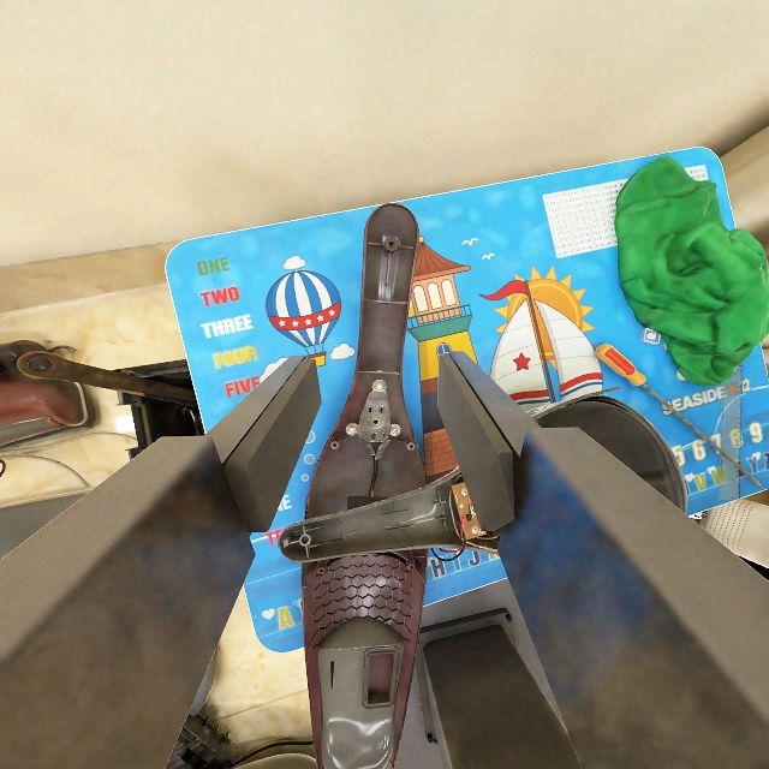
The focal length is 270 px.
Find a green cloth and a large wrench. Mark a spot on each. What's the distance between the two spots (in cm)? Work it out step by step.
Green cloth: pixel (701, 309), depth ≈ 26.3 cm
Large wrench: pixel (179, 393), depth ≈ 40.3 cm
Offset in the image plane ≈ 62.1 cm
Depth offset = 40.3 − 26.3 = 14.0 cm
Straight-line distance = √(offset in the image plane² + depth offset²) = √(62.1² + 14.0²) = 63.7 cm
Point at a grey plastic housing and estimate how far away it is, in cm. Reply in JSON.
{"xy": [406, 517], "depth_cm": 20.1}
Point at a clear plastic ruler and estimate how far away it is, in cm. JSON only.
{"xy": [728, 398], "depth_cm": 30.6}
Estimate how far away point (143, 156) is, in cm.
25.9
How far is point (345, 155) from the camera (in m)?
0.307
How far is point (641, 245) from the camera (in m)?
0.277
